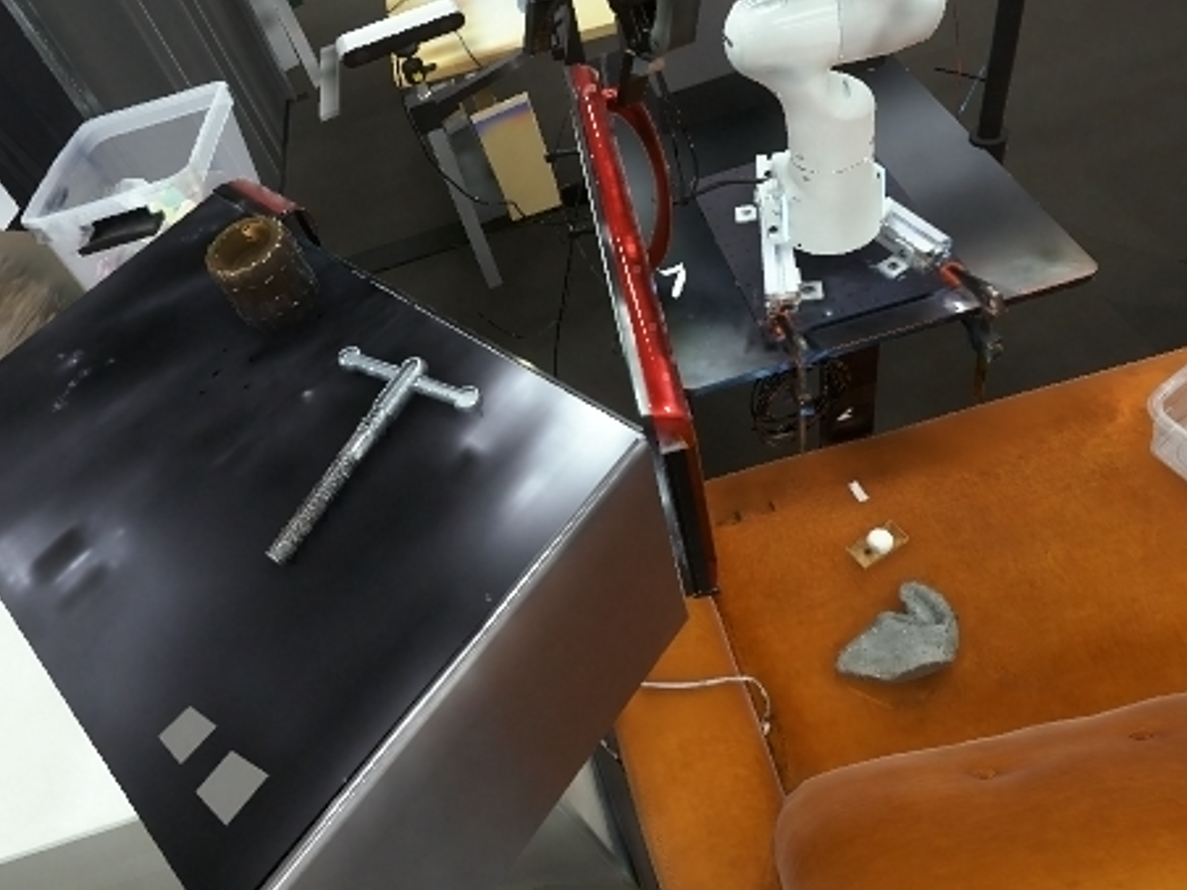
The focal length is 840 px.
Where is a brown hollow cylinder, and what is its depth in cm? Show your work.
Location: (277, 261)
Edge pixels: (218, 285), (291, 236)
Span in pixels = √((291 - 218)² + (285 - 236)²) = 88 px
True span ≈ 5.9 cm
Depth = focal length · true span / span in pixels = 840 · 5.9 / 88 = 56.3 cm
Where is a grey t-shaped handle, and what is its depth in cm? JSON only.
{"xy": [379, 423], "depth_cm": 50.7}
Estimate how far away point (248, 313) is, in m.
0.59
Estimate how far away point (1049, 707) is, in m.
1.12
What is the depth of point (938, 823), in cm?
81.4
